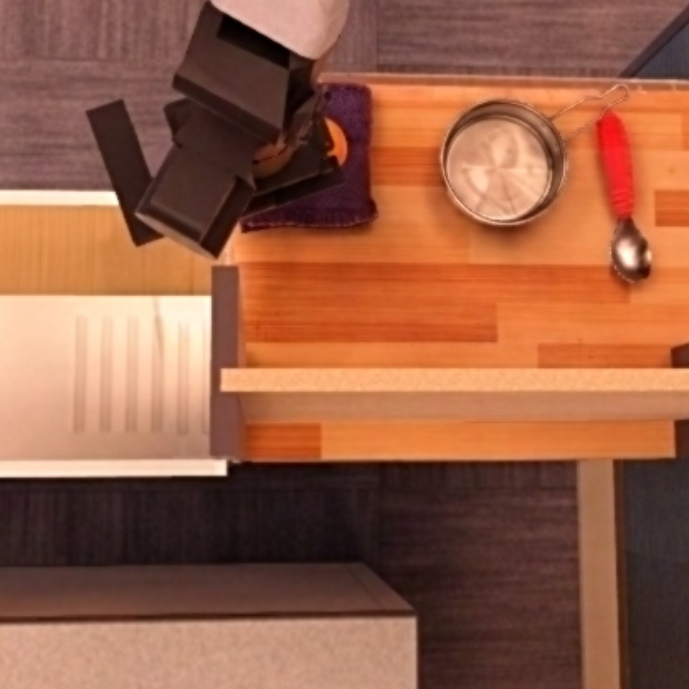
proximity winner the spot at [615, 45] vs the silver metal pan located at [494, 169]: the silver metal pan located at [494, 169]
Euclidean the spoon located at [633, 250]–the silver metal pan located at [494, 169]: 125mm
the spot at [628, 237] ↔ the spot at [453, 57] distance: 623mm
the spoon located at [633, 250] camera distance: 1030mm
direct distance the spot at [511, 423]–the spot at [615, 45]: 754mm
